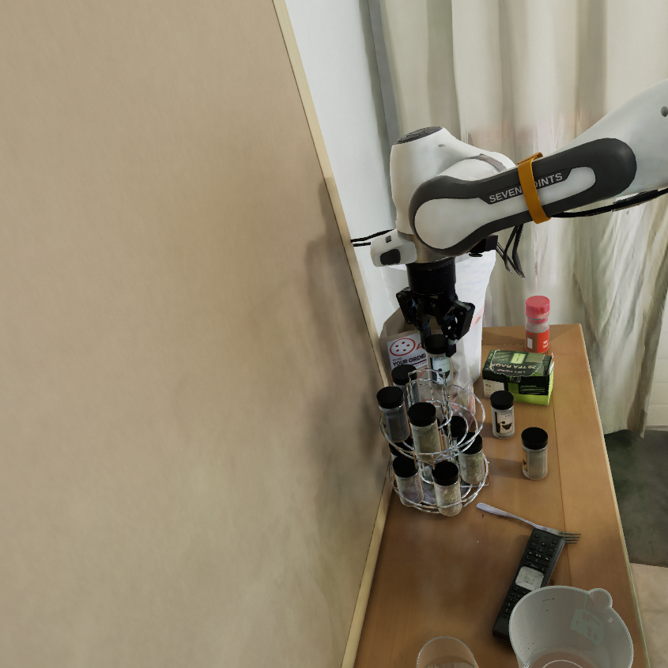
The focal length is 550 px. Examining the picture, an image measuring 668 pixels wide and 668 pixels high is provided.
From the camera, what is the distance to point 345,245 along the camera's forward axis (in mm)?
907

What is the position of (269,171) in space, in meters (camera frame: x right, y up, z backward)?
(-0.078, 0.197, -0.676)

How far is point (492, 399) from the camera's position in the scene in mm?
1054

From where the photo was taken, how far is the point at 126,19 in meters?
0.460

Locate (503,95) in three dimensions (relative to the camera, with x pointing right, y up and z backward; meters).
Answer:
(0.462, 0.647, -1.494)

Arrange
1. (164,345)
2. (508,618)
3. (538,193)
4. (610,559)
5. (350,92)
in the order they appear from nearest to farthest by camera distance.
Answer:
(164,345), (538,193), (508,618), (610,559), (350,92)

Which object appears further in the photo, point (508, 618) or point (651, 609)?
point (651, 609)

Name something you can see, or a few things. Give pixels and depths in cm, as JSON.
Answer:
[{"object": "seasoning bottle", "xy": [532, 345], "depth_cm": 127.4}, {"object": "clear measuring jug", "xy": [575, 654], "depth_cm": 72.7}, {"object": "spice bottle", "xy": [535, 466], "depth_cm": 96.4}, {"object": "spice rack", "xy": [427, 497], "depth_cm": 99.5}]

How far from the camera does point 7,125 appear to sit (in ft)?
1.139

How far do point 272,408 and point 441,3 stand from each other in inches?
50.69

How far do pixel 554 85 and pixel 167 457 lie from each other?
1.468m

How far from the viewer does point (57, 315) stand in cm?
36.7

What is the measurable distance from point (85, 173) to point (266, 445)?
12.98 inches

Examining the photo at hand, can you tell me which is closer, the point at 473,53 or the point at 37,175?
the point at 37,175

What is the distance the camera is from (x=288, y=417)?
664 mm

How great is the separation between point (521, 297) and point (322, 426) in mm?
1218

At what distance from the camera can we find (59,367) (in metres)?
0.365

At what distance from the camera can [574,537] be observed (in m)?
0.871
